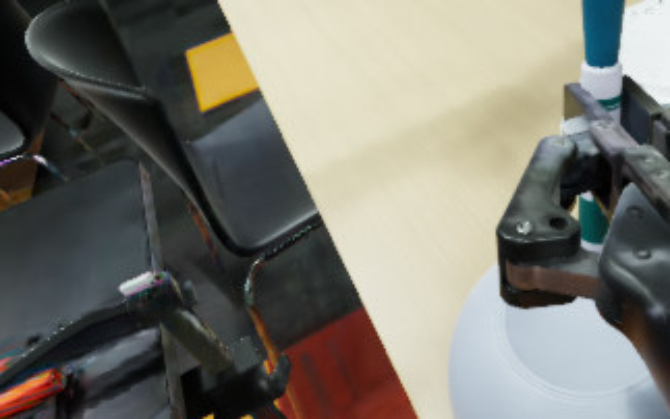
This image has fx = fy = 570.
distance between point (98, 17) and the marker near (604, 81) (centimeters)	100.4
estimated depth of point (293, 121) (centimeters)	63.0
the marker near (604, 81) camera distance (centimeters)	20.6
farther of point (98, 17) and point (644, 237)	point (98, 17)
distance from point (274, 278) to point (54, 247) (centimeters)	113.6
